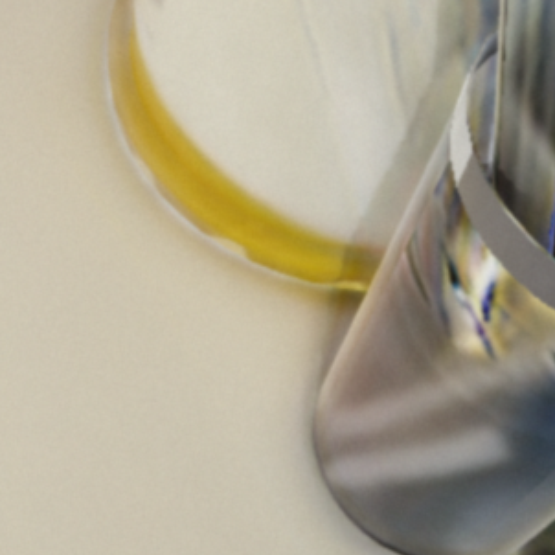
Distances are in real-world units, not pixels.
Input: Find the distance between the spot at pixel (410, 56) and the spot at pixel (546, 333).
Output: 0.052m
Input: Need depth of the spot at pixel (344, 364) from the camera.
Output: 0.199m
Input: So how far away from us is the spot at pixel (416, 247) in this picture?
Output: 0.166m
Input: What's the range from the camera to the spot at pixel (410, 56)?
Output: 0.175m
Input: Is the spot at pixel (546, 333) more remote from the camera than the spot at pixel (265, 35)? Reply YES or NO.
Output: NO
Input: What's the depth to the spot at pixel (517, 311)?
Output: 0.149m
